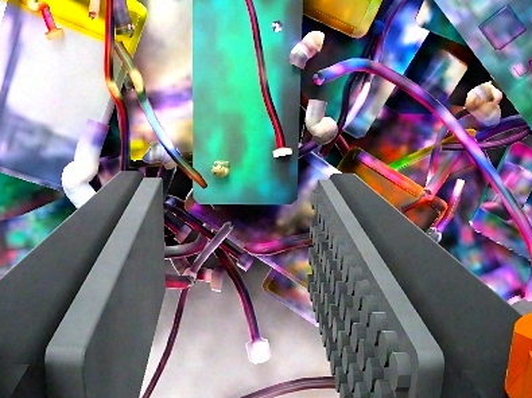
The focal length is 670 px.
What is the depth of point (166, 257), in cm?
11.9
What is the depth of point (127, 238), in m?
0.077
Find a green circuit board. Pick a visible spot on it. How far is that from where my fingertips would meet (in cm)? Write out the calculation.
Where the fingertips would meet: at (236, 239), depth: about 11.1 cm
Green circuit board: at (218, 92), depth: about 10.7 cm
Forward = object depth - fingertip depth = 10.7 - 11.1 = -0.4 cm
Right of the fingertips: about -0.3 cm
Down from the fingertips: about -2.3 cm
Straight-line distance = sqrt(forward^2 + right^2 + down^2) = sqrt((-0.4)^2 + (-0.3)^2 + (-2.3)^2) = 2.4 cm
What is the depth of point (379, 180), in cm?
11.9
